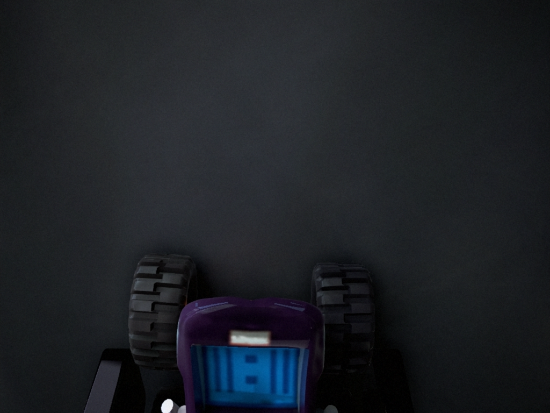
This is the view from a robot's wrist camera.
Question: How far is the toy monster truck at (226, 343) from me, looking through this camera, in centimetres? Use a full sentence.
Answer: The distance from the camera to the toy monster truck at (226, 343) is 9.1 centimetres.

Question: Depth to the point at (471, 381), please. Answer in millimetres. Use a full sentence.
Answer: The depth of the point at (471, 381) is 150 millimetres.

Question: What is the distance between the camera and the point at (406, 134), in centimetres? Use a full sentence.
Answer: Relative to the camera, the point at (406, 134) sits at a depth of 12.0 centimetres.

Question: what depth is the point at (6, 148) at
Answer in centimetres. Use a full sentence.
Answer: From the lens, the point at (6, 148) is about 12.1 centimetres away.

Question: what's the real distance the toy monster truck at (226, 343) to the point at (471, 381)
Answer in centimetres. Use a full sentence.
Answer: The 3D distance between the toy monster truck at (226, 343) and the point at (471, 381) comes to 9.0 centimetres.

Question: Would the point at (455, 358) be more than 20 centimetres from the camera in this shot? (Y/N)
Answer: N

